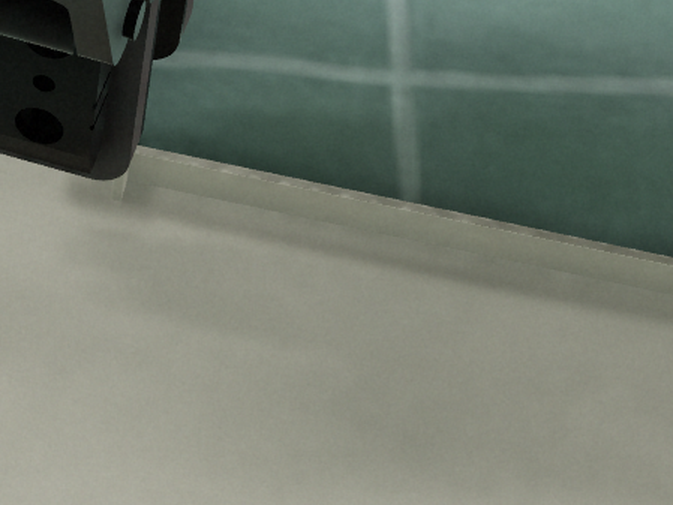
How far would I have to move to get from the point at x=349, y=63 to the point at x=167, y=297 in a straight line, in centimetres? 5.9
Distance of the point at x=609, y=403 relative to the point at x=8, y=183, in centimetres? 8.8
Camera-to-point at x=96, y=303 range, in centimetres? 56.2
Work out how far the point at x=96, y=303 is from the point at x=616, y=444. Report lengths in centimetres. 7.2
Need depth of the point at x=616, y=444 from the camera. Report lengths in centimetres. 55.8
